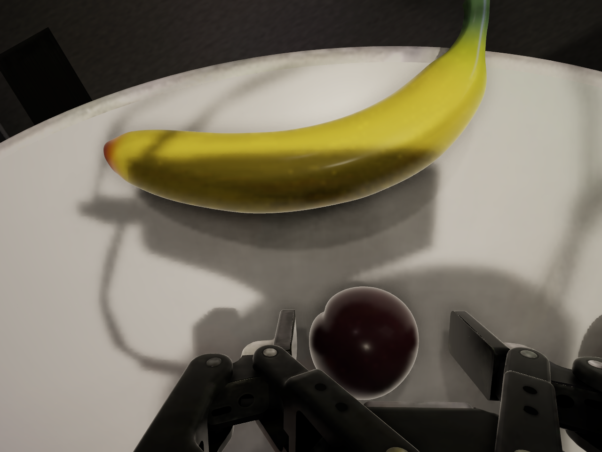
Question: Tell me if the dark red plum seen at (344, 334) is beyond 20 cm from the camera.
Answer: No.

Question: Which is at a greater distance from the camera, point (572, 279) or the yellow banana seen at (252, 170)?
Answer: point (572, 279)

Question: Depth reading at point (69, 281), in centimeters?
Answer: 17.6

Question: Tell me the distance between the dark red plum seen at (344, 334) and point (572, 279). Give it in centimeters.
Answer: 13.7

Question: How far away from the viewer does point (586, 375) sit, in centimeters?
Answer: 10.1

